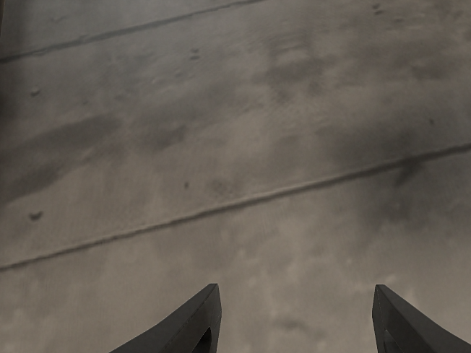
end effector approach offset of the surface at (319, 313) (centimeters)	6.6
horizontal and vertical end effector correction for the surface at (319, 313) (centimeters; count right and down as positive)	[+1.7, +7.1]
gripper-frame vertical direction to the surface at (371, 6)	up
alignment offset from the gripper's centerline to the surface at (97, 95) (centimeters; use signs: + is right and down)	[-15.2, -4.1]
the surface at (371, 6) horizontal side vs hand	right
